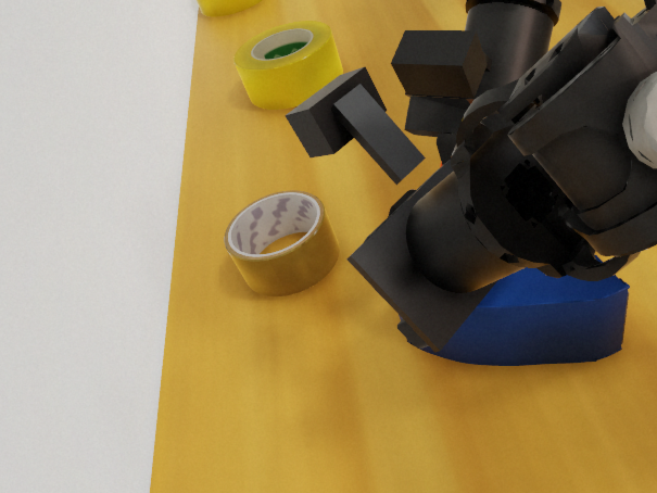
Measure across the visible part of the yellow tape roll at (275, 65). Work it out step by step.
Physical size ≈ 12.5 cm
Edges: (243, 84), (335, 44)
Size in pixels = sqrt((335 - 243)^2 + (84 - 44)^2) = 100 px
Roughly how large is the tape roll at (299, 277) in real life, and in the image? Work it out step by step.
Physical size ≈ 8.8 cm
Edges: (236, 267), (330, 220)
Size in pixels = sqrt((330 - 236)^2 + (267 - 220)^2) = 105 px
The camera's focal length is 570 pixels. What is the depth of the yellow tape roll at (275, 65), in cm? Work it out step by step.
Distance = focal length * physical size / size in pixels = 570 * 12.5 / 100 = 71.2 cm
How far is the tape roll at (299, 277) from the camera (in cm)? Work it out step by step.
Distance = focal length * physical size / size in pixels = 570 * 8.8 / 105 = 47.8 cm
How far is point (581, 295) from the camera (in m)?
0.34
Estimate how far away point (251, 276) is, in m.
0.48
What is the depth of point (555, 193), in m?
0.25
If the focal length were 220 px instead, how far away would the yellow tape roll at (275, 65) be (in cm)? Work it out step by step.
Distance = focal length * physical size / size in pixels = 220 * 12.5 / 100 = 27.5 cm
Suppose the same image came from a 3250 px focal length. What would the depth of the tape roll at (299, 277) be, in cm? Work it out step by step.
Distance = focal length * physical size / size in pixels = 3250 * 8.8 / 105 = 272.4 cm
